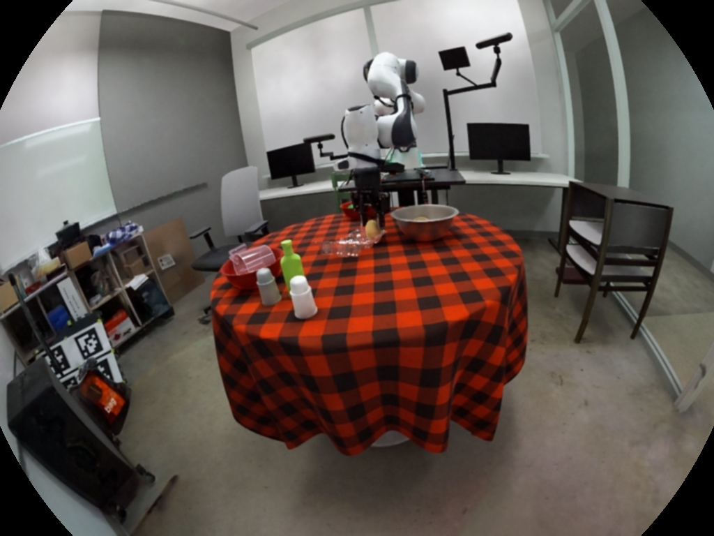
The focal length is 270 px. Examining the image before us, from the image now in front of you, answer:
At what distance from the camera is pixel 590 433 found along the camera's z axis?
651 mm

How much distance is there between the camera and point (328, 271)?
0.64 metres

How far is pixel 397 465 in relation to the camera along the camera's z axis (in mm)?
803

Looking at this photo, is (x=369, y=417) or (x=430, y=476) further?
(x=430, y=476)

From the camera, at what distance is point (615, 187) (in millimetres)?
1036

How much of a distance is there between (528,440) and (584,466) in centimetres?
28.4

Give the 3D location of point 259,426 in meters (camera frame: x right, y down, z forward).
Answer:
(-0.299, 0.483, 0.687)

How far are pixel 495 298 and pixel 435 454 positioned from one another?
2.451ft

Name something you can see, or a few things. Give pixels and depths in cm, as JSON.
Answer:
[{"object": "clear plastic egg carton", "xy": [346, 250], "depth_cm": 62.9}, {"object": "grey shaker", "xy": [263, 276], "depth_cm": 50.6}, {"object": "white shaker", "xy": [309, 308], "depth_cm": 46.7}, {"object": "metal bowl", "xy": [438, 220], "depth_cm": 67.0}]

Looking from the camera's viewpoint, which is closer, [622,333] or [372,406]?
[372,406]

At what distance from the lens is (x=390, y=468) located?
79.3 cm

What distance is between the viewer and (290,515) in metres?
0.64

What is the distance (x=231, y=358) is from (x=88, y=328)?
5.323 feet

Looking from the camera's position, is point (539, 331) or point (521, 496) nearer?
point (521, 496)

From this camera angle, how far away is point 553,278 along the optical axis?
1.76 m

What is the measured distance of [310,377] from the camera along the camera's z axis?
426 millimetres

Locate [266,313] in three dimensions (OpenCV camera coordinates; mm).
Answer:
(-177, 88, 503)

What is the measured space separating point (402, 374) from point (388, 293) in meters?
0.16
